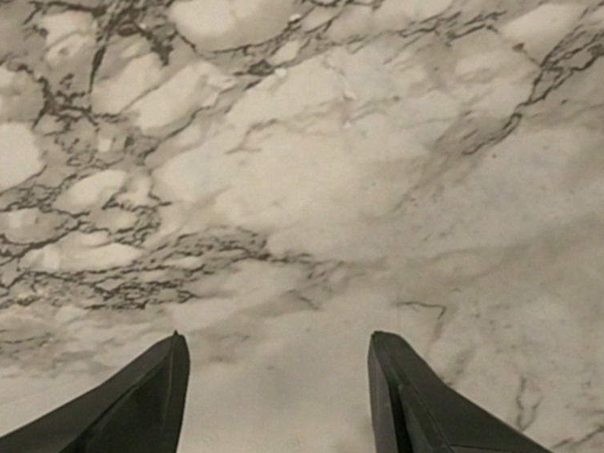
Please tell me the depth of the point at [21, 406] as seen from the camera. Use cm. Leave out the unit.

22.3

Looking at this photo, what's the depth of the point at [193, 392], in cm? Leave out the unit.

21.6

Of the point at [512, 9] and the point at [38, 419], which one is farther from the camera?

point at [512, 9]

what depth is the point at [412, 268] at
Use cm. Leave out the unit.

20.3

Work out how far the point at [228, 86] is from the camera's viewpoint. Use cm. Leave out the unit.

20.2

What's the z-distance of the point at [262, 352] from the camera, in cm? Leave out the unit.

21.2

